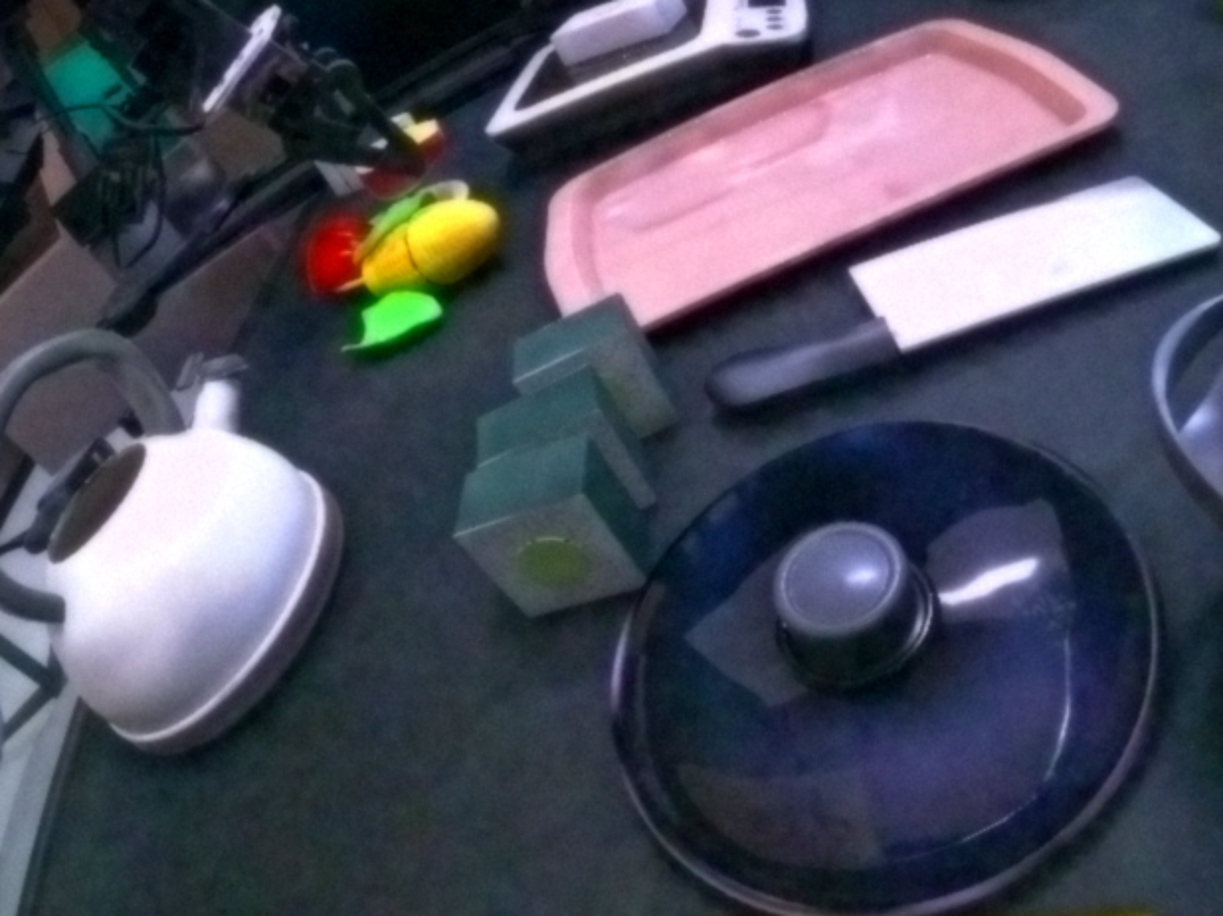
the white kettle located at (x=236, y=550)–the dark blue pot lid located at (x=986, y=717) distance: 0.216 m
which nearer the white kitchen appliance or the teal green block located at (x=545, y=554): the teal green block
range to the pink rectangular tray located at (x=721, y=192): 0.328 m
